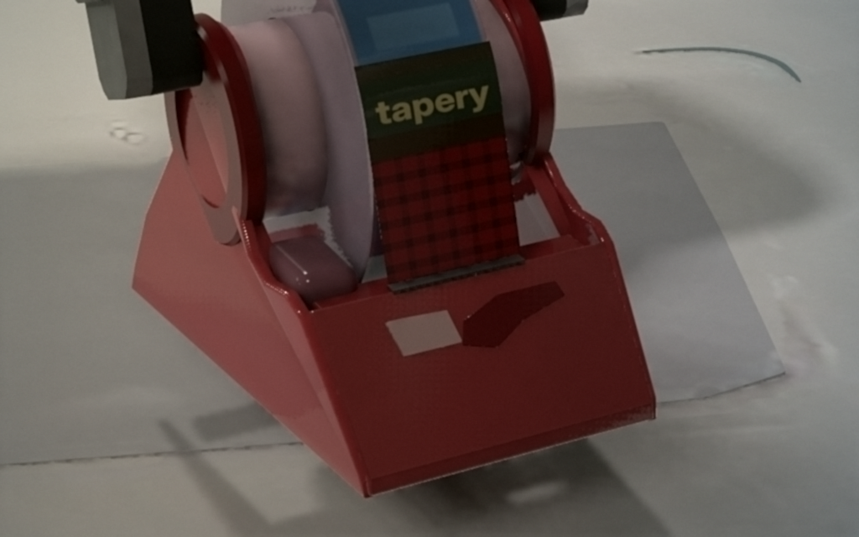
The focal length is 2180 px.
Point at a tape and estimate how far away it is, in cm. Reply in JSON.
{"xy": [341, 185], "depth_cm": 38.6}
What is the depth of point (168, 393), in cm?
44.1
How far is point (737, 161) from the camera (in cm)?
54.5
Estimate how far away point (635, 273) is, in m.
0.49
